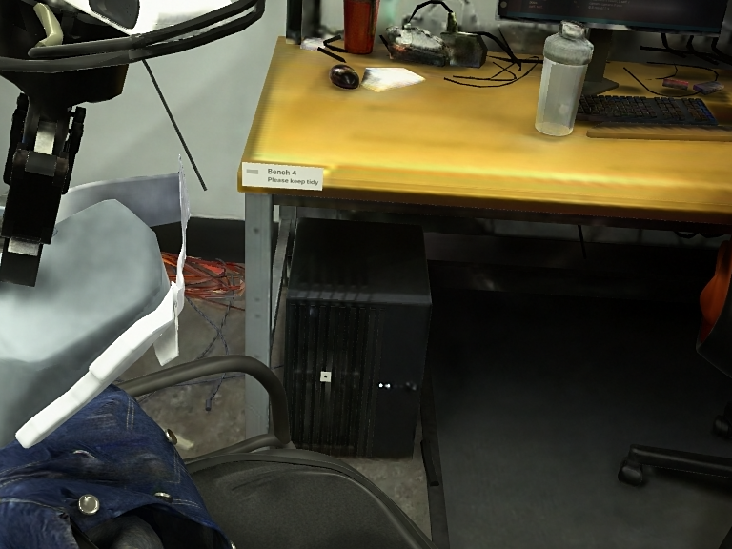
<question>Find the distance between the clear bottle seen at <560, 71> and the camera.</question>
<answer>6.2 feet</answer>
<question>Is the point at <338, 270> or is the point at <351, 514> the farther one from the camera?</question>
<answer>the point at <338, 270></answer>
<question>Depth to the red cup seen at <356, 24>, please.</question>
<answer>7.6 feet</answer>
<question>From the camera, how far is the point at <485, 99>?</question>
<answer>7.0 feet</answer>
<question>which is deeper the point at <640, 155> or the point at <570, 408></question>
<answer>the point at <570, 408></answer>
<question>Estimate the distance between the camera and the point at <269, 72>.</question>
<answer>7.2 feet</answer>
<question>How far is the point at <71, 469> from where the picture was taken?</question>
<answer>2.4 feet</answer>
